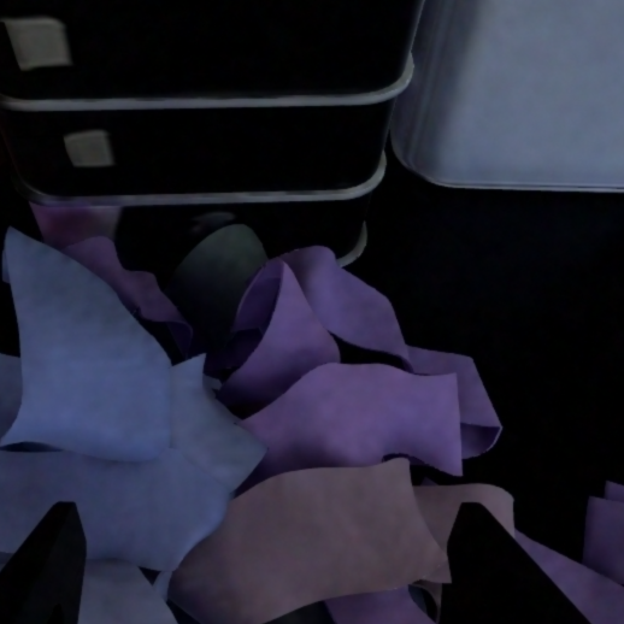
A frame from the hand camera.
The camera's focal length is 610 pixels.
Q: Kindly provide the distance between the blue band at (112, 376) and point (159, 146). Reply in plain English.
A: About 140 millimeters.
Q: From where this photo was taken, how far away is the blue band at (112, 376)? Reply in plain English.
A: The depth is 225 millimeters.
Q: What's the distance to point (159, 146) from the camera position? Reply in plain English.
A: The depth is 311 millimeters.
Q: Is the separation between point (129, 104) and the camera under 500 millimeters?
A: Yes
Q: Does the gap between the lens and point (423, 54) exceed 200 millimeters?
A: Yes
